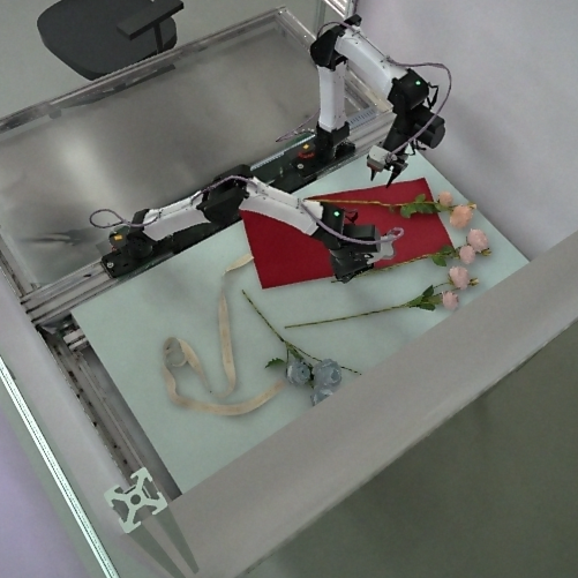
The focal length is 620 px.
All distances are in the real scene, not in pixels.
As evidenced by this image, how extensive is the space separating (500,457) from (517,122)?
1.25 metres

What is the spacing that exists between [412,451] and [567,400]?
656 mm

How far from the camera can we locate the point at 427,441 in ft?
7.42

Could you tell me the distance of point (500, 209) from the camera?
179.9 centimetres

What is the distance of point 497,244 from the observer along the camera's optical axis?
1.75m

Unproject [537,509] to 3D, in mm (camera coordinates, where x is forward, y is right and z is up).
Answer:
(2175, 868, -771)

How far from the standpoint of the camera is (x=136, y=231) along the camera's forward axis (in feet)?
4.88

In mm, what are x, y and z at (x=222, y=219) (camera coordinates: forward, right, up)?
(1375, -148, 153)

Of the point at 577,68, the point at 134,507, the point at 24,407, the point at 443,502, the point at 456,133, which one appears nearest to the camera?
the point at 134,507

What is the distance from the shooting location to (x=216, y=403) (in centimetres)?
146.3

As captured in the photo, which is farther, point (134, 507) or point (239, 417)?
point (239, 417)

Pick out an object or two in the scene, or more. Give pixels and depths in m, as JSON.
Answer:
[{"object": "cream ribbon", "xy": [193, 359], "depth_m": 1.499}, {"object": "orange flower", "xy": [462, 215], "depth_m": 1.721}, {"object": "pink flower", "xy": [474, 241], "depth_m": 1.695}, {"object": "grey-blue flower", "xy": [329, 374], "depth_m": 1.418}]

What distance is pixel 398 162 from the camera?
149.1 cm

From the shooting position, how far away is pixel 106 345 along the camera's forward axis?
1.51m

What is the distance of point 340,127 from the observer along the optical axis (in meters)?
1.70

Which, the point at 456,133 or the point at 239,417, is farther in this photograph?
the point at 456,133

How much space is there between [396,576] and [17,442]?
1288 mm

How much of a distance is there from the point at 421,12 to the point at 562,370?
1499mm
